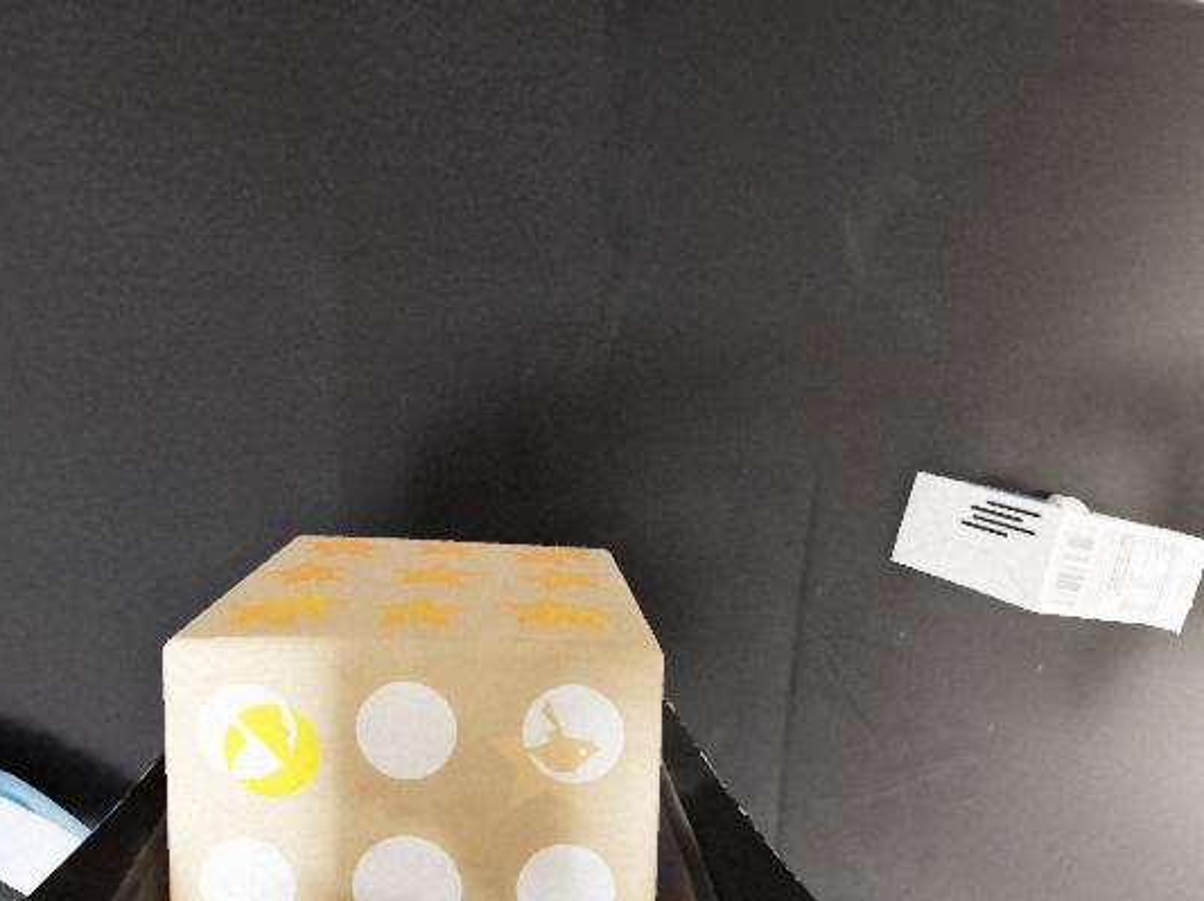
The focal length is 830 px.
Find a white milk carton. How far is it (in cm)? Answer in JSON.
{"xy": [1051, 536], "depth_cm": 30.8}
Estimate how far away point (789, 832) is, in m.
0.376
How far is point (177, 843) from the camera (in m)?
0.094
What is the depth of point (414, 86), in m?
0.246
